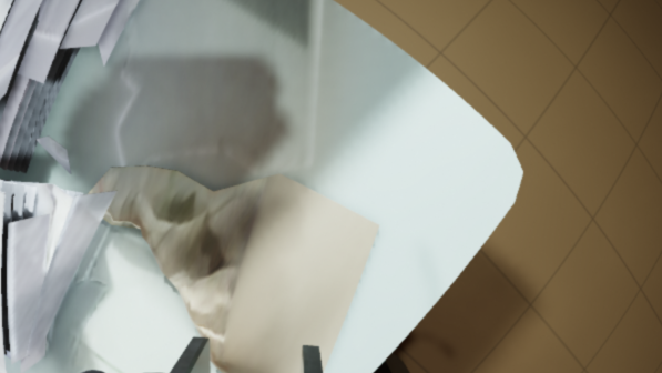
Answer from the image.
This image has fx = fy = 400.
Q1. How far do I need to slide sideways to line up with the beige sheet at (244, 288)? Give it in centimeters. Number only. Use signs: + is right.
A1. -2.4

Q2. In the wrist view, how should the gripper be shifted to sit in line with point (71, 230)? Give it in centimeters. Number only. Positive means right and down.
A2. -16.4, -3.7

Q3. Report the horizontal and vertical correction that brings the gripper in line with point (20, 116). Give it in centimeters. Number only. Use signs: + is right and down.
A3. -22.6, -13.6

Q4. how far forward must the claw go to be level with the beige sheet
Give it in centimeters. Number only.
A4. 14.5

Q5. how far forward must the claw go to be level with point (20, 116)
Give it in centimeters. Number only.
A5. 14.2

Q6. Compute the distance along the gripper's forward axis from the finger tips to point (71, 230). Give it in centimeters. Number only.
A6. 13.2

